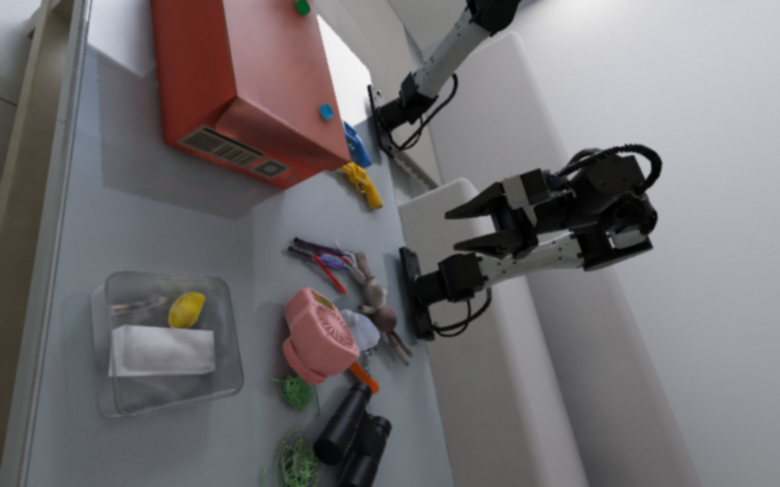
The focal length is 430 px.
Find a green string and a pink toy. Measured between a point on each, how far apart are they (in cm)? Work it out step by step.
Green string: at (298, 394), depth ≈ 52.3 cm
Pink toy: at (313, 346), depth ≈ 49.0 cm
Offset in the image plane ≈ 7.0 cm
Depth offset = 52.3 − 49.0 = 3.3 cm
Distance = √(offset in the image plane² + depth offset²) = √(7.0² + 3.3²) = 7.7 cm
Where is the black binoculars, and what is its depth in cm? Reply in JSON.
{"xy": [350, 417], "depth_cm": 55.7}
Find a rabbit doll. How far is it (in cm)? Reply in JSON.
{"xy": [382, 312], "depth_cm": 74.4}
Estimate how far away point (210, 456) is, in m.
0.409
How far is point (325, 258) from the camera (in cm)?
68.5
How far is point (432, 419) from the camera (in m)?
0.824
